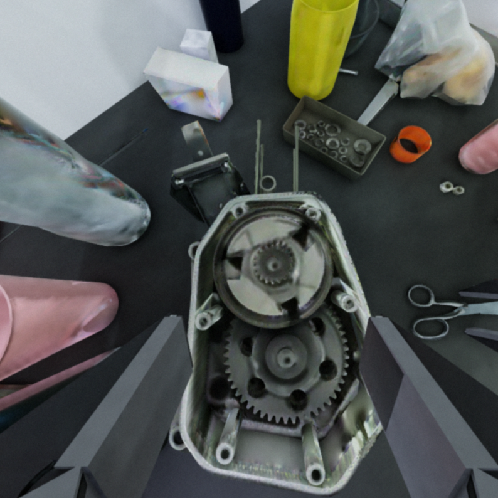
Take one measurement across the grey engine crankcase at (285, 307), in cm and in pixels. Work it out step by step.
Real span ≈ 12.0 cm
Edge pixels: (190, 307), (368, 308)
Span in pixels = √((368 − 190)² + (308 − 307)²) = 178 px
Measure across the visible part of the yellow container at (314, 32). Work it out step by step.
Real span ≈ 8.0 cm
Edge pixels: (290, 28), (349, 38)
Span in pixels = √((349 − 290)² + (38 − 28)²) = 60 px
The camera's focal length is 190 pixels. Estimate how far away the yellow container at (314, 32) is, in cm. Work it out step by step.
Depth = focal length × real span / span in pixels = 190 × 8.0 / 60 = 25.3 cm
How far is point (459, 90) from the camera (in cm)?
30.5
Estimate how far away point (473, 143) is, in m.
0.287
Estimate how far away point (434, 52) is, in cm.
29.6
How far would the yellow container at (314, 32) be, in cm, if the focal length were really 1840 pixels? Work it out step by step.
Depth = focal length × real span / span in pixels = 1840 × 8.0 / 60 = 245.3 cm
